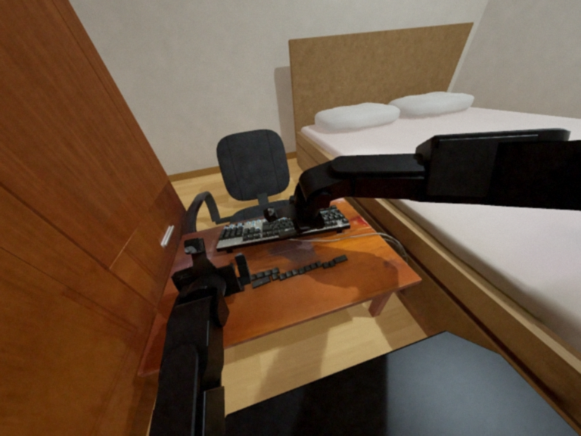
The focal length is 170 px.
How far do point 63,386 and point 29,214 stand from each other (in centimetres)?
29.4

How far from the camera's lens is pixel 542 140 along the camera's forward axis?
229 mm

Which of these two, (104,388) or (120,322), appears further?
(120,322)

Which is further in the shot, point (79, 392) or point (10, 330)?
point (79, 392)

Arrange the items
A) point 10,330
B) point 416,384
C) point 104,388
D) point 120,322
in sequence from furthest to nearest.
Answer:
point 120,322
point 104,388
point 416,384
point 10,330

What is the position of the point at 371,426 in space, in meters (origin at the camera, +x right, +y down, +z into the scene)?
(0.137, 0.352, 0.290)

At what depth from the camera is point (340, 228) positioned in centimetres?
56.8

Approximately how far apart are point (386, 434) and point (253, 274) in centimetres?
38.8

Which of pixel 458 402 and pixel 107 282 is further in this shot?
pixel 107 282

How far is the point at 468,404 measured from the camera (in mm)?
299

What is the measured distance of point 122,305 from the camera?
0.42m

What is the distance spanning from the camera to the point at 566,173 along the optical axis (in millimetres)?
216

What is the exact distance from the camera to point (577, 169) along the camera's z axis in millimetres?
211

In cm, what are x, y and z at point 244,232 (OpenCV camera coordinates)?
(-15.2, 4.9, 57.0)

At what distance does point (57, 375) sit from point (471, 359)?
2.460 feet

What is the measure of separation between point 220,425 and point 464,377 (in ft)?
1.42

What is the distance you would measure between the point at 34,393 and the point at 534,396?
809mm

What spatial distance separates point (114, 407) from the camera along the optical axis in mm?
359

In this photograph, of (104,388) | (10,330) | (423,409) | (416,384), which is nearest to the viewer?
(10,330)

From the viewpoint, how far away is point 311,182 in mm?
332

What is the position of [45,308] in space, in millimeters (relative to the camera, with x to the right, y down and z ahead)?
(-408, 151, 287)

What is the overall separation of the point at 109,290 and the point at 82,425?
0.23 meters

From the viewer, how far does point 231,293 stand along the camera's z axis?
0.36m
